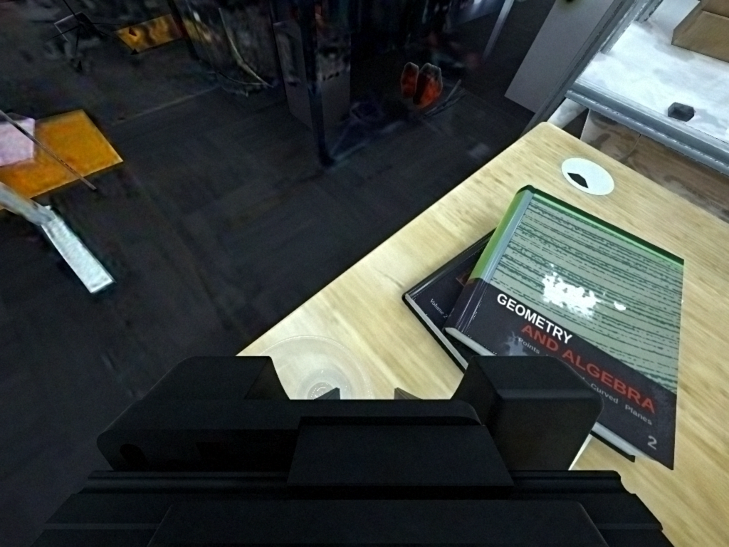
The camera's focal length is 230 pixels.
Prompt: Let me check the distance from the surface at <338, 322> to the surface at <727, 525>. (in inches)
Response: I'd say 16.7in.

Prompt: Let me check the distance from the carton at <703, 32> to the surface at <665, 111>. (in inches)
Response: I'd say 19.0in.

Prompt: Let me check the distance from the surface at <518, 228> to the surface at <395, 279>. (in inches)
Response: I'd say 6.3in.

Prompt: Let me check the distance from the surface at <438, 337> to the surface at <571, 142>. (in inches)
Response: I'd say 20.0in.

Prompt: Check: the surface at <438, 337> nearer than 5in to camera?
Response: Nope

